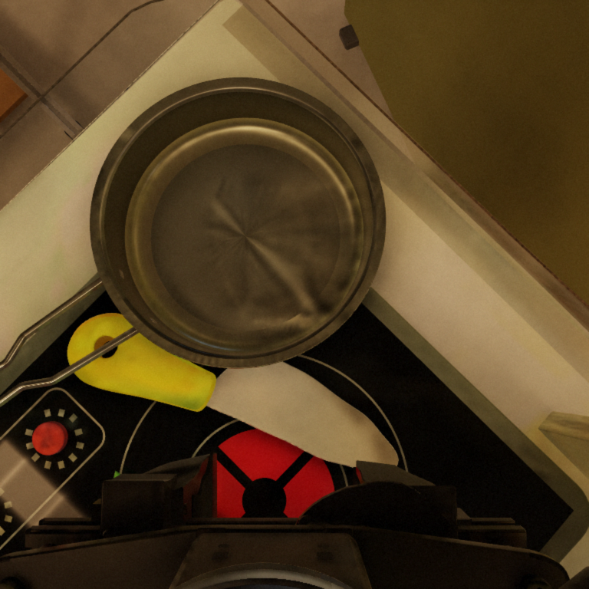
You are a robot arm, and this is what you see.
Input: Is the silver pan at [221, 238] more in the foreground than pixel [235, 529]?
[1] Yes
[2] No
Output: [2]
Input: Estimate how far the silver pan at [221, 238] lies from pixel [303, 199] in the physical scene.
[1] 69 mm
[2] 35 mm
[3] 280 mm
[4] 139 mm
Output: [2]
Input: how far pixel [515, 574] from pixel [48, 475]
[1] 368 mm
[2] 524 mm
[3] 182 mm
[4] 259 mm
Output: [3]
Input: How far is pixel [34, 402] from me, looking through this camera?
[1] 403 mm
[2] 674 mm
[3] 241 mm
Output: [3]
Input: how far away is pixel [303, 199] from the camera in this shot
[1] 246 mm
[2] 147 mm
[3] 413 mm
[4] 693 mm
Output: [1]
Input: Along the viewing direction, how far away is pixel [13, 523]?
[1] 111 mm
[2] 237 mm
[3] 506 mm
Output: [2]
